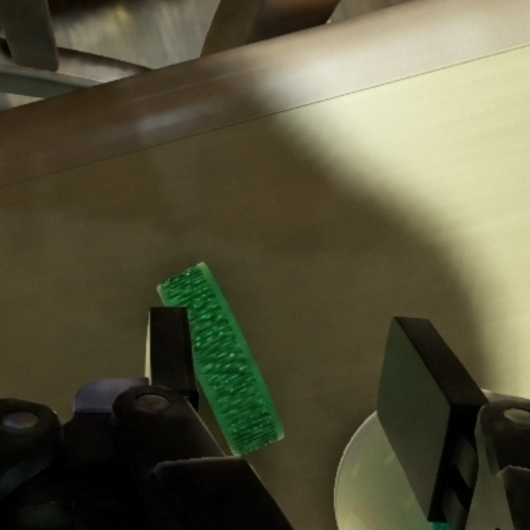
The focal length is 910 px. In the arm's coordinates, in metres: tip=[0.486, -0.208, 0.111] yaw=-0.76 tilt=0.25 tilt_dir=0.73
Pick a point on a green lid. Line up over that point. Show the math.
Green lid: at (233, 377)
Going straight down, the gripper lands at: (224, 298)
Offset right in the picture ≈ 0.003 m
Offset up in the picture ≈ -0.021 m
Picture right, in the arm's axes = (cos(yaw), sin(yaw)) = (cos(-0.76), sin(-0.76)) = (0.725, -0.689)
Picture up, in the arm's axes = (-sin(yaw), cos(yaw)) = (0.689, 0.725)
Move = offset right × picture right + offset up × picture up = 0.003 × (0.725, -0.689) + (-0.021) × (0.689, 0.725) = (-0.012, -0.017) m
Goal = tip + move = (0.486, -0.208) + (-0.012, -0.017) = (0.474, -0.225) m
Length of the move = √((-0.012)² + (-0.017)²) = 0.021 m
Lined up before the move (within 0.02 m)? 0.021 ≥ 0.02, so no
